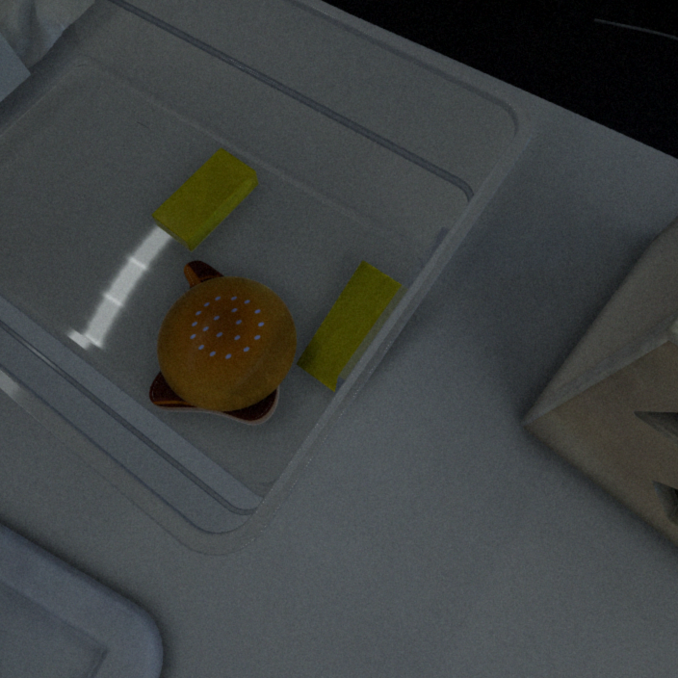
depth at the brown toy located at <163, 391> - 11.4 inches
distance camera to the yellow block located at <223, 192> - 12.7 inches
the spot at <174, 580> depth (from camera) - 11.0 inches
the spot at <342, 309> distance to camera - 11.7 inches
the spot at <64, 609> depth (from camera) - 10.4 inches
depth to the spot at <374, 320> - 11.6 inches
lens-to-spot at <502, 628> distance - 10.8 inches
distance camera to the spot at <192, 315> - 11.2 inches
